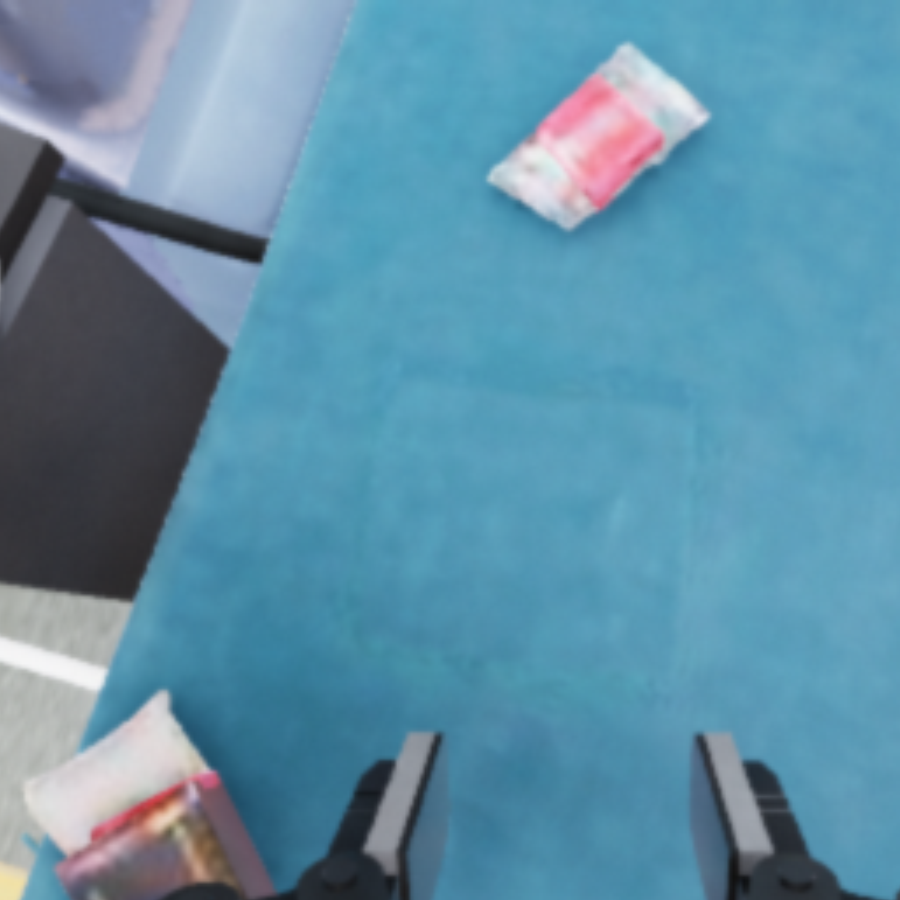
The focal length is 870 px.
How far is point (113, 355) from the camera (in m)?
0.366
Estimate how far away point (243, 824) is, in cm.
27.2
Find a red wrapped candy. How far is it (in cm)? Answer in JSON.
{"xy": [604, 141], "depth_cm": 30.4}
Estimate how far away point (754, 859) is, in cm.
13.0
